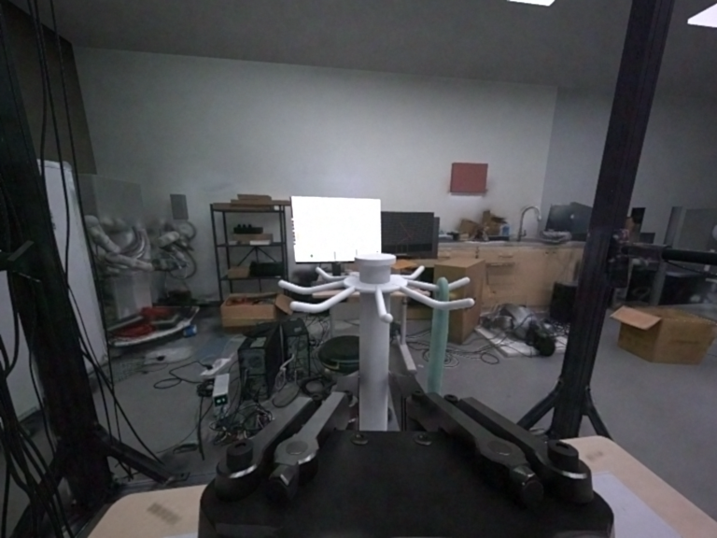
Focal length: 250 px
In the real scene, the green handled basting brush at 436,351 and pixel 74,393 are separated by 52.3 inches, point to point.
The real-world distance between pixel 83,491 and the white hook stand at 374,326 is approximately 58.8 inches.
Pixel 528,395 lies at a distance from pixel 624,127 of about 58.0 inches.
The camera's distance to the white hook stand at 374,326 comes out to 5.8 inches.
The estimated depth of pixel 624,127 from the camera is 36.4 inches.
